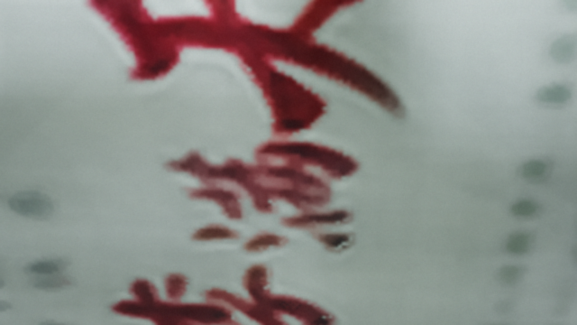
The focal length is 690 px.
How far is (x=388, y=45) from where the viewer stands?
0.229 ft

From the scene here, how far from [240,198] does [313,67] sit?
19 mm

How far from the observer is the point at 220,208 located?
0.269 ft

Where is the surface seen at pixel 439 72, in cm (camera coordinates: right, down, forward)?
(1.6, -0.9, 7.1)

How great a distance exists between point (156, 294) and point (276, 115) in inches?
1.23

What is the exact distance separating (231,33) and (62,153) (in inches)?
0.97

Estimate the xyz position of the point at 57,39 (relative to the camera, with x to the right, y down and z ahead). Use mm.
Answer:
(-24, -13, 71)

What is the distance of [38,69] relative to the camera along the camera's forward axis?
7.3cm

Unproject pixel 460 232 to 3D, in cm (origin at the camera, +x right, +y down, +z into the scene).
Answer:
(2.0, 0.8, 8.2)

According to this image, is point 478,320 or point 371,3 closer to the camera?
point 371,3

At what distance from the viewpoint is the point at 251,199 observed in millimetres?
81

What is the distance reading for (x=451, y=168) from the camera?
0.254 ft

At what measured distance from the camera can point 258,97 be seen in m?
0.07

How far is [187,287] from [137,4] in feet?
0.12

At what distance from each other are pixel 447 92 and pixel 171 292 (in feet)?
0.14

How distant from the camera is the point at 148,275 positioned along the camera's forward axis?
0.289ft

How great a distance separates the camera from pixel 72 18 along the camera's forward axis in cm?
6.9

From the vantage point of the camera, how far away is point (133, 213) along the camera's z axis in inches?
3.26

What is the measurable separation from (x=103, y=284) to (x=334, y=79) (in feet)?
0.14
